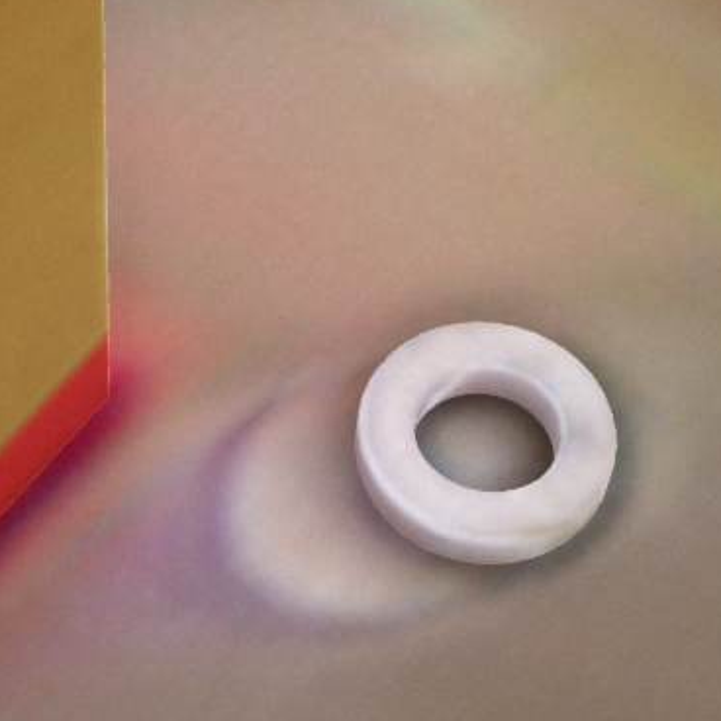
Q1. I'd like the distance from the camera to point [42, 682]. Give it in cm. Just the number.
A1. 32.2

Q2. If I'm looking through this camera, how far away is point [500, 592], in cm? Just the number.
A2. 33.5

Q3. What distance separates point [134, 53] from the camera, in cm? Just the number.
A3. 38.4

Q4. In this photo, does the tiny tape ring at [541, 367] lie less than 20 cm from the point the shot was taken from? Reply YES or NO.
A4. NO

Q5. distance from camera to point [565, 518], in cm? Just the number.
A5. 33.2

